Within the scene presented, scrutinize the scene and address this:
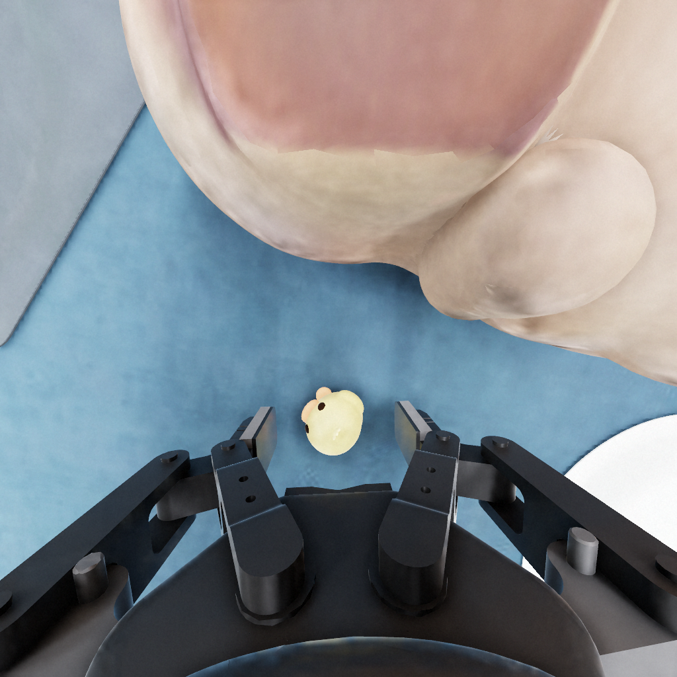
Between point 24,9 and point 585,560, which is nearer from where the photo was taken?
point 585,560

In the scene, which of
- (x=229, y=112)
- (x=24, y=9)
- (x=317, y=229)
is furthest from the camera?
(x=24, y=9)

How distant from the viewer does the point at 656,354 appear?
0.219ft

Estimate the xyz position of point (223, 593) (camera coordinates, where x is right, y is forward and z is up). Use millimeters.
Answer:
(-22, 52, -48)

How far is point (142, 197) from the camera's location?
14.2 centimetres

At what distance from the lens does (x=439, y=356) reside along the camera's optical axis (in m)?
0.160

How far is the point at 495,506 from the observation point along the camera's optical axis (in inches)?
3.76

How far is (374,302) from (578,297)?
4.41 inches

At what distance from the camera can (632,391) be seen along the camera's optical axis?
16.7cm

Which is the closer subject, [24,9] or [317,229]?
[317,229]

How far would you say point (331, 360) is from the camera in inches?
6.22

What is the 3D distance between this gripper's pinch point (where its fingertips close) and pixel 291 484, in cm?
5.6

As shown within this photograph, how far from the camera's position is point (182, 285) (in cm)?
14.9

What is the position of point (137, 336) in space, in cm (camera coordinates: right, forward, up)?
(-11.0, 15.2, 0.1)

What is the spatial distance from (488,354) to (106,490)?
0.784ft

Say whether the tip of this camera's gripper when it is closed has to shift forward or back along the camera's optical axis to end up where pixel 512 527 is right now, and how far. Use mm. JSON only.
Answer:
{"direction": "back", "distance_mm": 62}

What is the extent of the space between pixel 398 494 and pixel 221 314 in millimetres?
126

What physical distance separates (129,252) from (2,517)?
0.584ft

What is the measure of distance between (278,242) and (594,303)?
8.1cm

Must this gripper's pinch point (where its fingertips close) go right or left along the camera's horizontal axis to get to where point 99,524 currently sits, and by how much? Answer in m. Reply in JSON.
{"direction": "left", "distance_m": 0.057}

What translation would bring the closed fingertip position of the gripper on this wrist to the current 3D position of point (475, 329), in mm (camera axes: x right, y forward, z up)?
(79, 10, 50)

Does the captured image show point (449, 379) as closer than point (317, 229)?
No

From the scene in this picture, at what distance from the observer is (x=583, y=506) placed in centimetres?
6.9

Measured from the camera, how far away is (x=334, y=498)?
0.076m

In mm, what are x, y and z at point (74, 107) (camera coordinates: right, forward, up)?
(-126, 133, 110)

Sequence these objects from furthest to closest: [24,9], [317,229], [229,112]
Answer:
[24,9] > [317,229] > [229,112]

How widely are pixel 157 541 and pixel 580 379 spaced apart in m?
0.218
